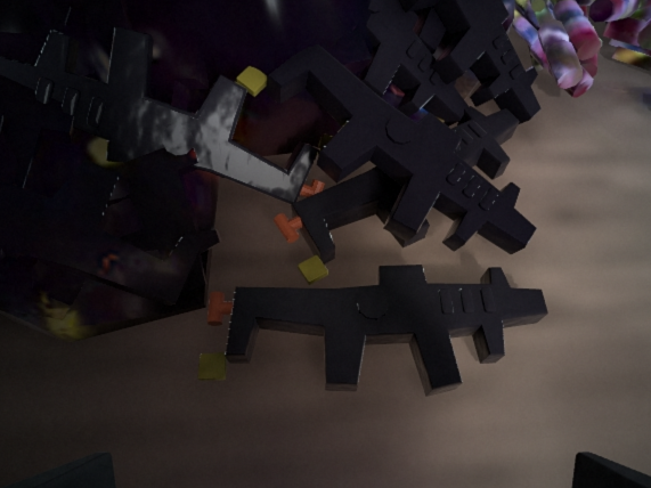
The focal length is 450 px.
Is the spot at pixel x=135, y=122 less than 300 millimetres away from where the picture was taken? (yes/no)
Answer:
Yes.
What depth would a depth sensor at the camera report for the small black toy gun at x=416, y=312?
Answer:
Maybe 142 millimetres.
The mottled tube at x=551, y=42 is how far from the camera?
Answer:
Maybe 192 millimetres.
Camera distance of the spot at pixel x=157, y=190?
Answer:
151 millimetres or so.
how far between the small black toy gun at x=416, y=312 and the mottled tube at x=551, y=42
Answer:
I'd say 137 millimetres.
